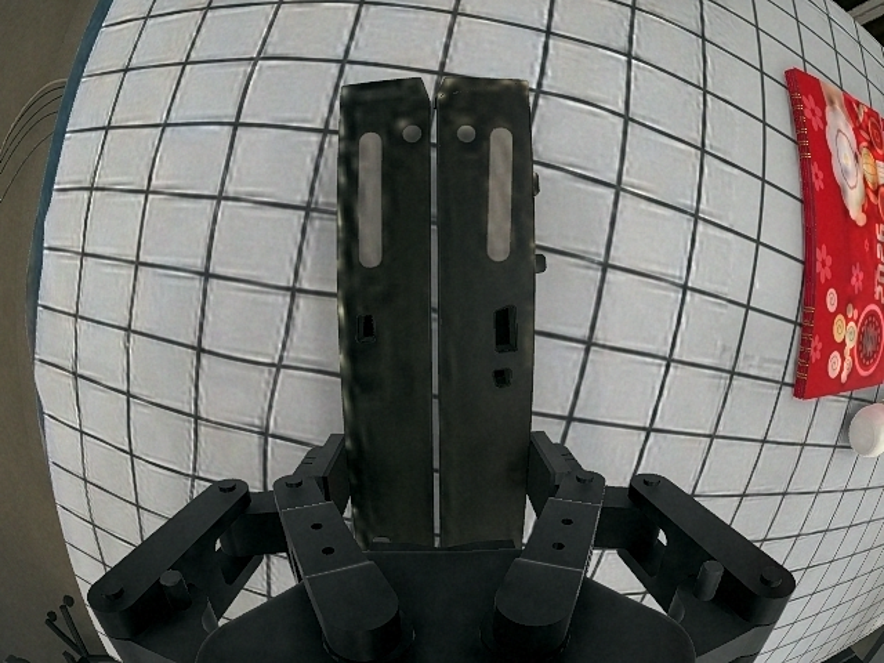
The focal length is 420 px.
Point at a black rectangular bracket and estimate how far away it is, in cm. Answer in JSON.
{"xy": [492, 138], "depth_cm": 12.2}
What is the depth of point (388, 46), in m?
0.16
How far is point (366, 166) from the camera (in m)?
0.12
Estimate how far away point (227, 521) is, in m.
0.09
